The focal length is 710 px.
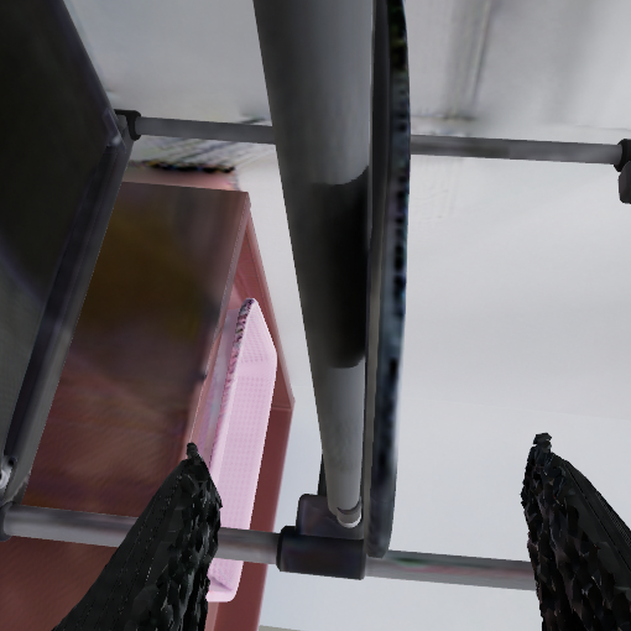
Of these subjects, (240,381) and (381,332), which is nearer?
(381,332)

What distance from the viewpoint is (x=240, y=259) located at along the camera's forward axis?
588mm

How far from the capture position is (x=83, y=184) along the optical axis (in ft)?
1.384

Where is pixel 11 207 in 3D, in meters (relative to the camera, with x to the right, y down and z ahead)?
(-0.148, -0.053, 0.350)

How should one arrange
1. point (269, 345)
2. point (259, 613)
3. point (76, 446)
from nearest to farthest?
point (76, 446) → point (269, 345) → point (259, 613)

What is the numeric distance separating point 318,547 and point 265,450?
1.839 ft

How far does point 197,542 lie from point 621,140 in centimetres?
42.3

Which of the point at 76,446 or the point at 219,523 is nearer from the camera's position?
the point at 219,523

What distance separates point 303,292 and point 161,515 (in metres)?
0.057

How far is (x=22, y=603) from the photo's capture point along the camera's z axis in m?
0.409

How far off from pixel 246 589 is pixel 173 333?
454 mm

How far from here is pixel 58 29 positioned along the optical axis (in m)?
0.370

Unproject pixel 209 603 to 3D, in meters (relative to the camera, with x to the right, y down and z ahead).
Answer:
(-0.112, 0.304, 0.766)

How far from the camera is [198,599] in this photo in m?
0.108

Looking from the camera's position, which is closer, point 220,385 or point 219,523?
point 219,523

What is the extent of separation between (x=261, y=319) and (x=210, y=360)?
0.283ft

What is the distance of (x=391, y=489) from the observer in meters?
0.097

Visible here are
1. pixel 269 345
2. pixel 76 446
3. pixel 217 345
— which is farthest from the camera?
pixel 269 345

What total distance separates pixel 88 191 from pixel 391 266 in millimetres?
382

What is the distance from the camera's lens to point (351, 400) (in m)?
0.190

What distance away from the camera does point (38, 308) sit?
0.386 meters

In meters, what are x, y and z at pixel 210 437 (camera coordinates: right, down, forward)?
(-0.069, 0.081, 0.477)

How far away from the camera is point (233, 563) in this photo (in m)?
0.580
